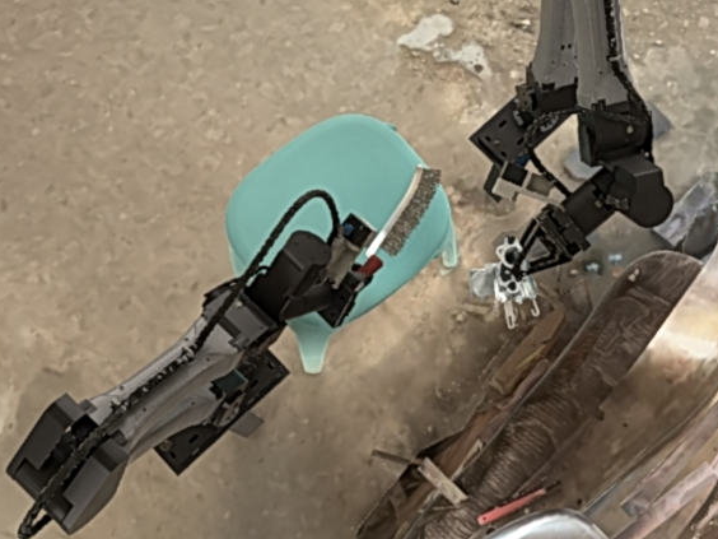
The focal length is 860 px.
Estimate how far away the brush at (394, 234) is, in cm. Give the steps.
Actual size ~ 17.8 cm
Opposite edges: (372, 273), (434, 168)
Size in pixels = sqrt((434 - 372)**2 + (273 - 168)**2) = 122 px
Depth = focal length * actual size / size in pixels = 860 * 17.8 / 122 = 125.5 cm
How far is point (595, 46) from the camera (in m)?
1.019
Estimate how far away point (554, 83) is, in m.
1.206
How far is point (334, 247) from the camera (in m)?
1.090
